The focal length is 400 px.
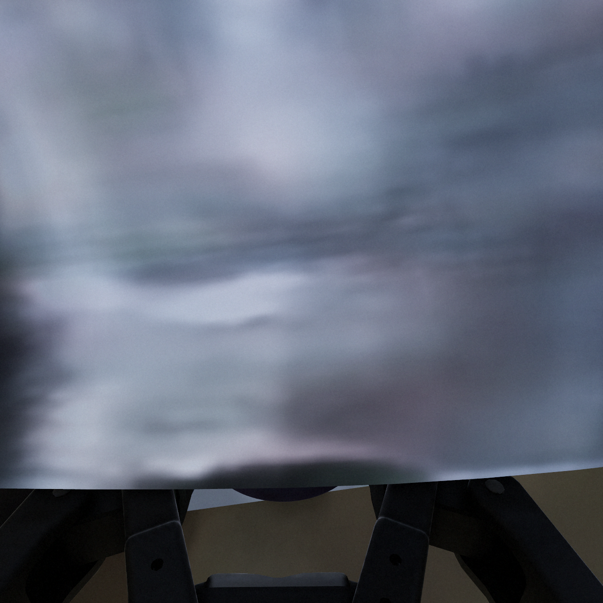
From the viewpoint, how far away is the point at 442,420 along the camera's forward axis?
0.093 m

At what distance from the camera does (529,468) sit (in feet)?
0.308

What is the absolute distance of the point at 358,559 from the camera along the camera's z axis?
0.491ft

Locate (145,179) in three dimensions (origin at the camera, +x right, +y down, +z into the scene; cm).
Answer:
(-3.6, -2.8, 9.4)

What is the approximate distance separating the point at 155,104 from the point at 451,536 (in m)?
0.129

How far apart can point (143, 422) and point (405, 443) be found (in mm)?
61

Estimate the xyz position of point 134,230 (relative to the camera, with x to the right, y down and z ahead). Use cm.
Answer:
(-4.0, -1.7, 9.6)

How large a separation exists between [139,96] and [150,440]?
7.8cm

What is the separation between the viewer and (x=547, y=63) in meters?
0.084

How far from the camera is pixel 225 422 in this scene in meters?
0.094

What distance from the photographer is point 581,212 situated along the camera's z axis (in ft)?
0.285

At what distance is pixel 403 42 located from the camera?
0.085 m

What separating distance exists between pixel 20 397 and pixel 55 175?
53mm

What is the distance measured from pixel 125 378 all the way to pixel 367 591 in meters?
0.069

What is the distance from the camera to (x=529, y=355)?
0.300 ft

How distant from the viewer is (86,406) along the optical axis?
0.313 ft

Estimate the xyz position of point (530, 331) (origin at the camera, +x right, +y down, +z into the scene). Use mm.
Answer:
(52, 7, 91)

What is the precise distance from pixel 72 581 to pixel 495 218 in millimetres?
136
